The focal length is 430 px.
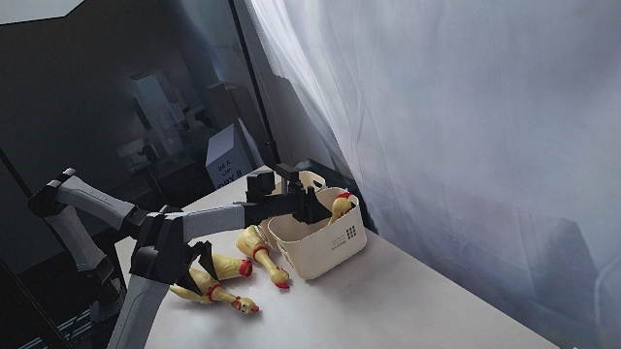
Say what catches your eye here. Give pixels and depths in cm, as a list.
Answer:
- yellow rubber chicken (253, 240): 128.4 cm

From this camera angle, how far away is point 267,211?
104.6cm

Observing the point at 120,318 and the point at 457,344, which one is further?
the point at 457,344

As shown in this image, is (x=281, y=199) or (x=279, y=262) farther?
(x=279, y=262)

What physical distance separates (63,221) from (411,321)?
0.941m

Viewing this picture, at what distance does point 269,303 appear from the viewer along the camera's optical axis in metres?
1.139

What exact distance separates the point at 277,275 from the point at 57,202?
0.620 m

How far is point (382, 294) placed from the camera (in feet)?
3.435

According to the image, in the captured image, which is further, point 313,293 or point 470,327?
point 313,293

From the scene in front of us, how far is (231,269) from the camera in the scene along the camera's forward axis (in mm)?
1239

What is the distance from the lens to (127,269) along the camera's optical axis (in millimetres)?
1520

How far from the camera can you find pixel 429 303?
97.8cm

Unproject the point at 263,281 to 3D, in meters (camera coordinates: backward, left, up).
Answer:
(-1.229, 0.135, -0.307)

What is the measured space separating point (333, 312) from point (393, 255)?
0.236 meters

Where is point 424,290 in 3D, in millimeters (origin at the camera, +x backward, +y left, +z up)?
(-1018, -271, -275)

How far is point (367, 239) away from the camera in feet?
4.110

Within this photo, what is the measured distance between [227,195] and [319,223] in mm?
624

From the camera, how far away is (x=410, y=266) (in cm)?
110.3
